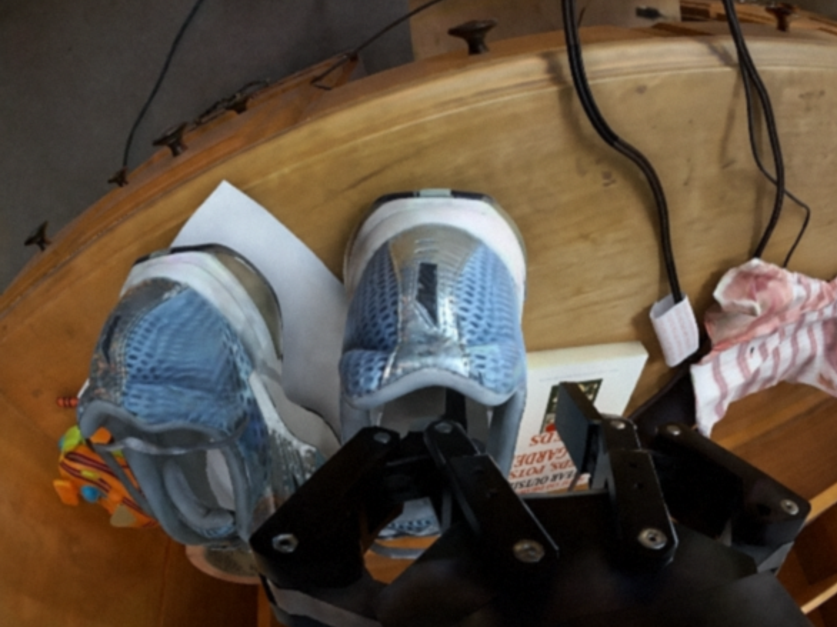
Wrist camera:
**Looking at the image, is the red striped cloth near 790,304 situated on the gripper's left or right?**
right

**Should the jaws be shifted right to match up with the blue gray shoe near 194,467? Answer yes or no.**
no

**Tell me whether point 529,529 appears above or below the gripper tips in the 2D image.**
below

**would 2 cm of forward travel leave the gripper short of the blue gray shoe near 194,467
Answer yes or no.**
yes

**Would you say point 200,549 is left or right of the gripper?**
left

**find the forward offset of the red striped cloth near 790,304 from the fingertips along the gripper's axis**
9.3 cm

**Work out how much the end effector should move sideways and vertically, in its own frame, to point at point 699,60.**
right by 10.1 cm; up by 16.4 cm

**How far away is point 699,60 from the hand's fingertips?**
19.5 cm

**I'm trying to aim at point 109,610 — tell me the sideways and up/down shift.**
left by 36.2 cm; down by 25.2 cm

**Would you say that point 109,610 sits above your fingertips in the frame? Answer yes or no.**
no

